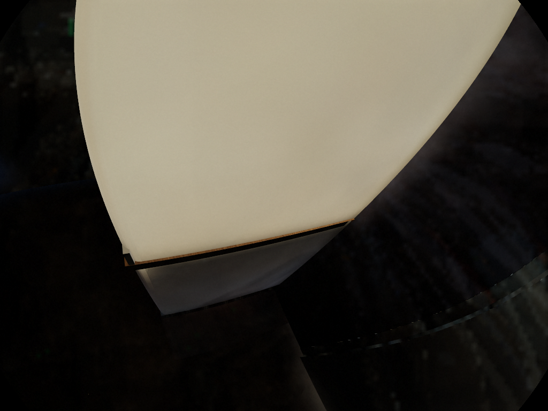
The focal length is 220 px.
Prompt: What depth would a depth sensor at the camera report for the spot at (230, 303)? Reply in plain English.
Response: Depth: 105.4 cm.

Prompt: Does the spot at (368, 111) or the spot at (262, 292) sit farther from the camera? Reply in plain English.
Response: The spot at (262, 292) is more distant.

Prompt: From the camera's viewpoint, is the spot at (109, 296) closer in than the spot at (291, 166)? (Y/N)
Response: N.

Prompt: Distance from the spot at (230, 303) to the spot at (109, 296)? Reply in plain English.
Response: Estimated: 64.2 cm.

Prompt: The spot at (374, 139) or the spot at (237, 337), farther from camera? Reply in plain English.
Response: Probably the spot at (237, 337).

